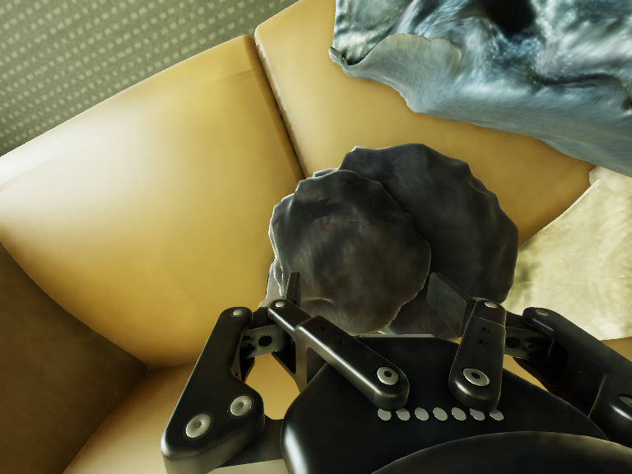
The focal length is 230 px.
Input: Estimate the true distance between the spot at pixel <263, 317> and the spot at pixel <146, 87>.
[a] 366 mm
[b] 171 mm
Output: a
Input: Give the depth of the spot at pixel <248, 121> relative to the camera.
[a] 662 mm
[b] 314 mm
Output: b
Input: Let me know the depth of the spot at pixel <263, 317>.
[a] 108 mm
[b] 463 mm
[c] 52 mm
[d] 224 mm
Output: a
Input: Where along the depth axis is the spot at pixel <383, 448>, counting from the camera?
[a] 38 mm
[b] 78 mm
[c] 54 mm
[d] 26 mm
Output: c
Input: Which of the spot at pixel <146, 87> and the spot at pixel <302, 317> is the camera farther from?
[a] the spot at pixel <146, 87>
[b] the spot at pixel <302, 317>
Output: a
Input: Is the spot at pixel <196, 238> nearer the camera than the spot at pixel <579, 27> is?
[a] No
[b] Yes
Output: a
Input: what is distance between the spot at pixel <248, 121> and the spot at pixel <196, 238>
[a] 417 mm
[b] 195 mm
Output: b
